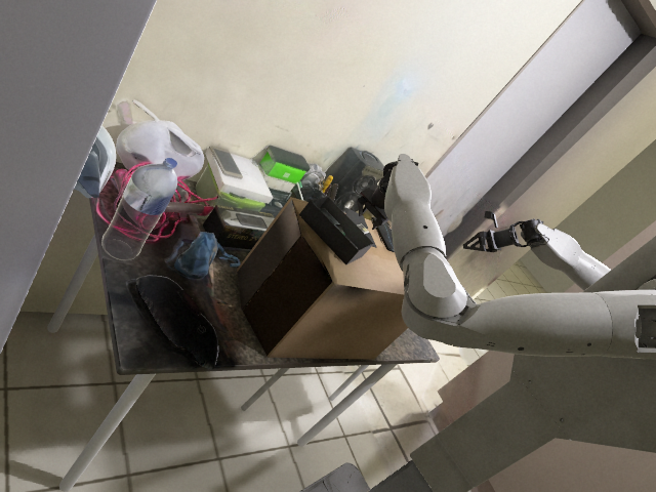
[request] I'd like the distance from the camera to the clear water bottle seen at (130, 227).
[reply] The clear water bottle seen at (130, 227) lies at roughly 1.14 m from the camera.
[request] Tell me the distance between the camera and the spot at (316, 258).
[reply] The spot at (316, 258) is at a depth of 1.17 m.
[request] Find the depth of the white container seen at (164, 141).
[reply] Judging by eye, the white container seen at (164, 141) is 1.36 m from the camera.
[request] In this picture, how far from the camera is the bright green box seen at (280, 170)?
[reply] The camera is separated from the bright green box seen at (280, 170) by 1.69 m.
[request] what is the distance from camera to the spot at (634, 9) minus the distance to the spot at (339, 260)
[reply] From the camera, the spot at (634, 9) is more distant than the spot at (339, 260) by 0.79 m.
